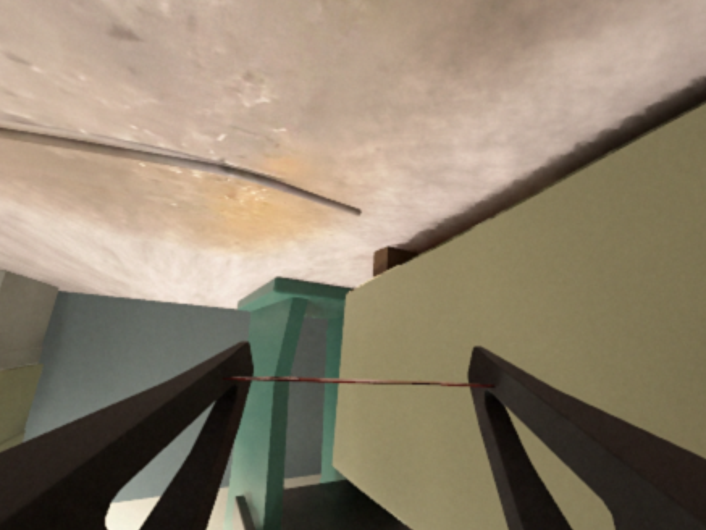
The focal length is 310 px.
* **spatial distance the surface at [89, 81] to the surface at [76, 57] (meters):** 0.023
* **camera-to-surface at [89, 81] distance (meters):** 0.242
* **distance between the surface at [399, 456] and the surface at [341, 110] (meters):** 0.394
